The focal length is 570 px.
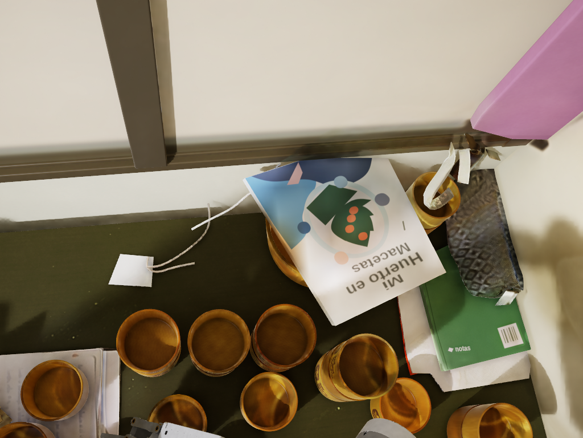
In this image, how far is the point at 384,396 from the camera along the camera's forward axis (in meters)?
0.92

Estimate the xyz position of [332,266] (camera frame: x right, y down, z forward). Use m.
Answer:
(0.063, 0.073, 0.875)

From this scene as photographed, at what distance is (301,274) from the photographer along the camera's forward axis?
2.849ft

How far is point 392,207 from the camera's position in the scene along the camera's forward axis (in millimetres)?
921

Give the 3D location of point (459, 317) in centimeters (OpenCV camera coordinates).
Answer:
(28.5, 16.7, 97.4)

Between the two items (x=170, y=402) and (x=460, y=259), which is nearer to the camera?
(x=170, y=402)

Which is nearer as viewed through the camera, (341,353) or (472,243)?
(341,353)

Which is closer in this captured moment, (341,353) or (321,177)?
(341,353)

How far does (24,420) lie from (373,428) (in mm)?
594

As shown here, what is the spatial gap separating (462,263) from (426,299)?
8.8 cm

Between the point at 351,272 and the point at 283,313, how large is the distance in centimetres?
12.3

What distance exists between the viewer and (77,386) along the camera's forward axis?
0.84 meters

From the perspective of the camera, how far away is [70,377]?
2.773 feet

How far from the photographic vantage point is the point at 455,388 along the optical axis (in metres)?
0.95

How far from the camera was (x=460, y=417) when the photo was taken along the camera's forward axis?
88.6 cm

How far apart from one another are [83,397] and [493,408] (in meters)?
0.61

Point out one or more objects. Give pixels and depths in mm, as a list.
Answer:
- white book [347, 255]: 885 mm
- grey patterned pouch [483, 251]: 991 mm
- wooden cup [263, 412]: 879 mm
- white strap [467, 155]: 861 mm

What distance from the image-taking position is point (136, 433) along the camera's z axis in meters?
0.63
